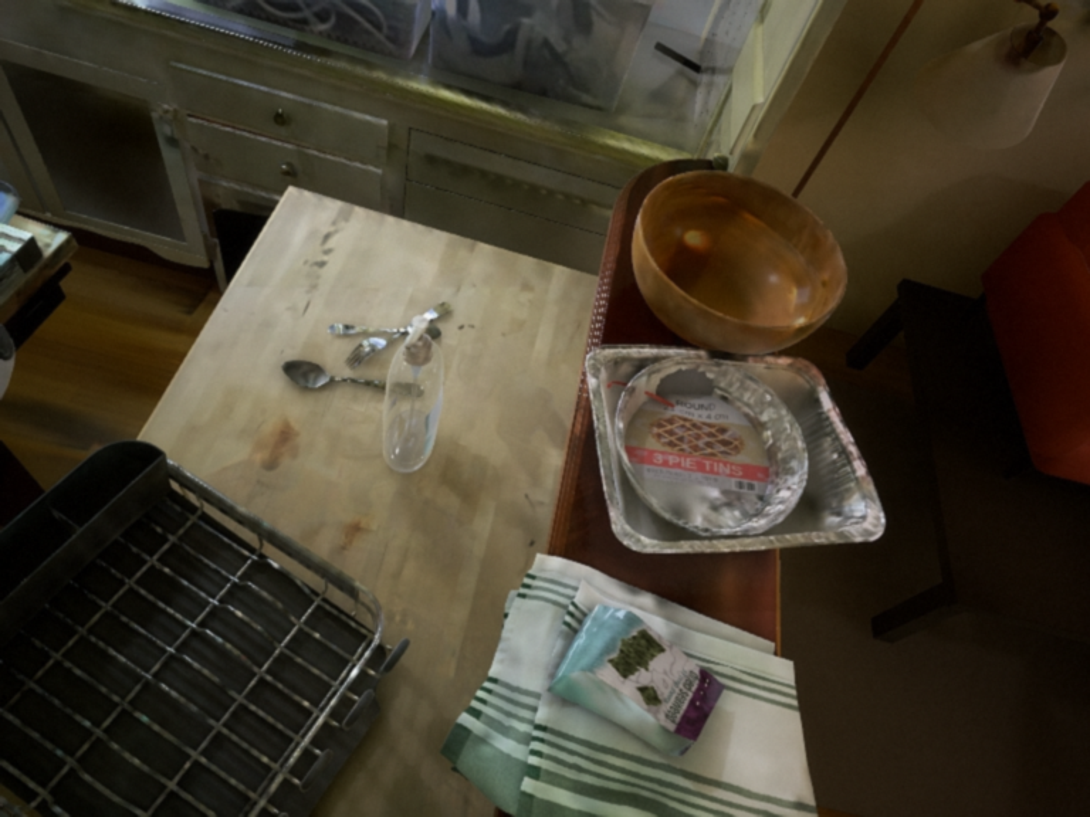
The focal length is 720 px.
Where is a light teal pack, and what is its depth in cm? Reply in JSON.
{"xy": [659, 697], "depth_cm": 65.8}
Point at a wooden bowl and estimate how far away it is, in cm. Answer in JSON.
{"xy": [777, 265], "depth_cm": 102.8}
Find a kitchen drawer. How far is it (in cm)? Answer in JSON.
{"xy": [256, 107], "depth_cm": 152.1}
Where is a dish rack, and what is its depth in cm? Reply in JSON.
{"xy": [254, 526], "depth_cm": 80.5}
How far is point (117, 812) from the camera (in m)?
0.676
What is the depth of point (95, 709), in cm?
71.2
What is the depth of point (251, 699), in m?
0.751
